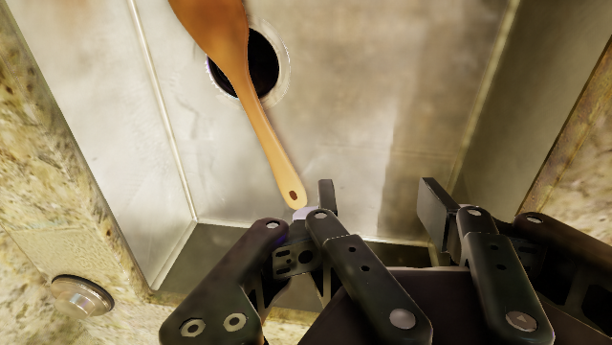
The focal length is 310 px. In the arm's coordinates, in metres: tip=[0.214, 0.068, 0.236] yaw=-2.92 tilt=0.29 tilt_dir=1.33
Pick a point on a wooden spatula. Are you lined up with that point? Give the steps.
Wooden spatula: at (228, 46)
Where the gripper would land: (367, 67)
Error right in the image ≈ -0.155 m
Error up in the image ≈ 0.024 m
Image right, in the arm's axes = (cos(yaw), sin(yaw)) = (cos(-2.92), sin(-2.92)) = (-0.976, -0.220)
Image up, in the arm's axes = (-sin(yaw), cos(yaw)) = (0.220, -0.976)
Move = error right × image right + error up × image up = -0.155 × (-0.976, -0.220) + 0.024 × (0.220, -0.976) = (0.157, 0.011) m
New position = tip + move = (0.214, 0.068) + (0.157, 0.011) = (0.371, 0.079) m
Length of the move = √(0.157² + 0.011²) = 0.157 m
Lined up (within 0.02 m)? 0.157 ≥ 0.02, so no
